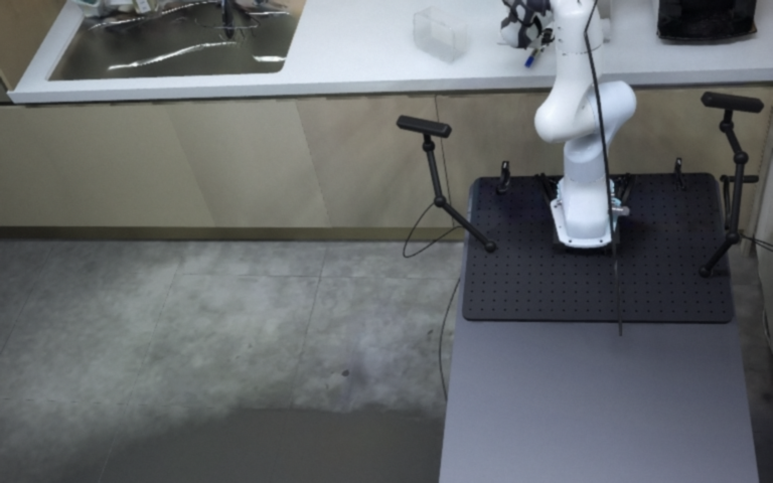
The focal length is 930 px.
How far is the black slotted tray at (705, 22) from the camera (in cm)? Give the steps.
Actual size ~ 13.7 cm
Edge pixels: (682, 24), (729, 21)
Size in pixels = sqrt((729 - 682)**2 + (24 - 21)**2) = 47 px
Distance = focal length * actual size / size in pixels = 930 * 13.7 / 47 = 271.1 cm
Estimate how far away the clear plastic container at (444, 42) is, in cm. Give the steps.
Actual size ~ 19.5 cm
Edge pixels: (412, 20), (466, 47)
Size in pixels = sqrt((466 - 412)**2 + (47 - 20)**2) = 60 px
Distance = focal length * actual size / size in pixels = 930 * 19.5 / 60 = 302.2 cm
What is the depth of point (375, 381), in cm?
320.8
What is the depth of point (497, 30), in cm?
301.2
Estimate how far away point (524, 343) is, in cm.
234.8
